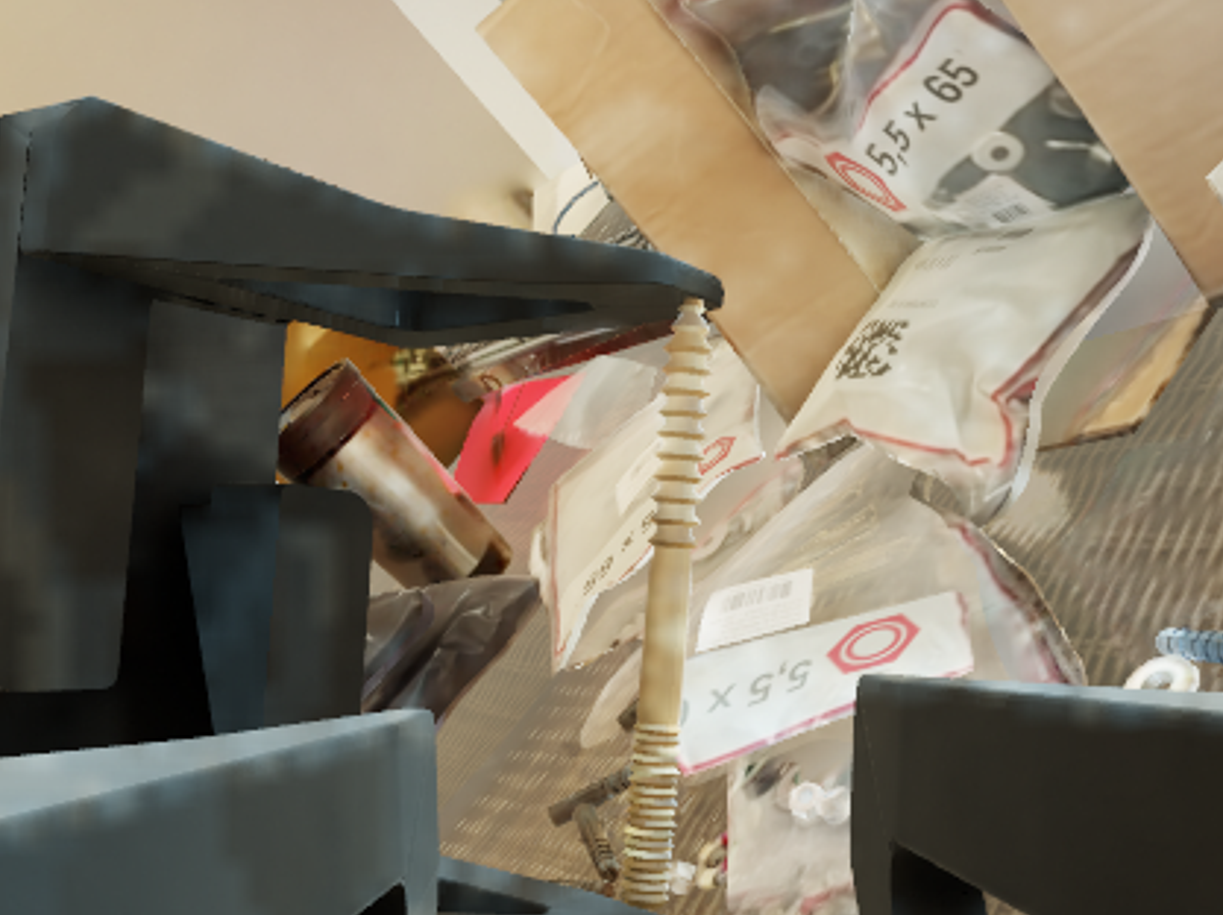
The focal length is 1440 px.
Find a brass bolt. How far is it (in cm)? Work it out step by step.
Position in the image: (670, 588)
Endpoints: (642, 908), (692, 299)
Span in the image = √((692 - 642)² + (908 - 299)²) = 611 px
Real span ≈ 6.6 cm
Distance = focal length × real span / span in the image = 1440 × 6.6 / 611 = 15.6 cm
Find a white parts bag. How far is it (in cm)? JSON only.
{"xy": [928, 347], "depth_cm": 58.3}
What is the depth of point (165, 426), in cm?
21.6
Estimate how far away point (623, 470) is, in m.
0.78
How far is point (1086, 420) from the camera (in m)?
0.57
